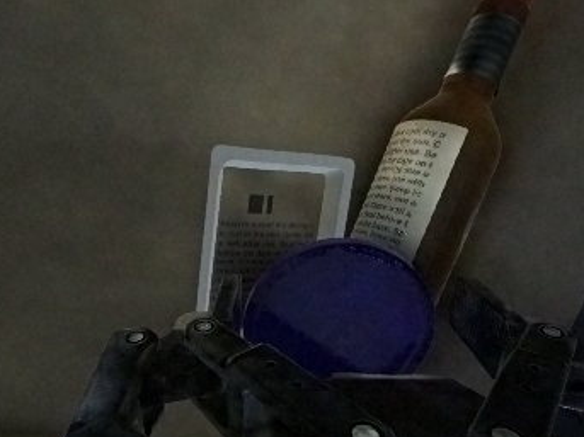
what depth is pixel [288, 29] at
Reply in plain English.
7.5 in, roughly.
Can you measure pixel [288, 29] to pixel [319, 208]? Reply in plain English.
Estimated: 3.3 in.
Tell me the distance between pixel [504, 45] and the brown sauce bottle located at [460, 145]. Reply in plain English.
It comes to 2.2 in.
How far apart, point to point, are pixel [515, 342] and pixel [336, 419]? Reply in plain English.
About 3.1 in, straight-line.
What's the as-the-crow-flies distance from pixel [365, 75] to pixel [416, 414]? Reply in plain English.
The distance is about 6.8 in.
